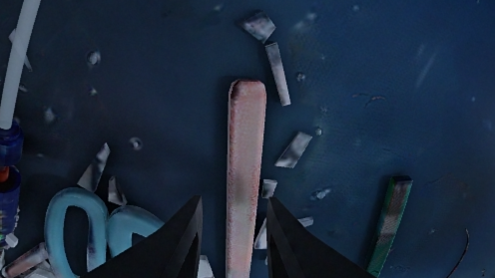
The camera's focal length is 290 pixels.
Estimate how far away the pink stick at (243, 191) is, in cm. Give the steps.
Physical size ~ 1.4 cm
Edge pixels: (226, 191), (258, 192)
Size in the image = sqrt((258 - 226)**2 + (192 - 191)**2) = 32 px
Depth = focal length * physical size / size in the image = 290 * 1.4 / 32 = 12.7 cm
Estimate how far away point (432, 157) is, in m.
0.124
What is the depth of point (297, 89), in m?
0.115
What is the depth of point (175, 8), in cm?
10.7
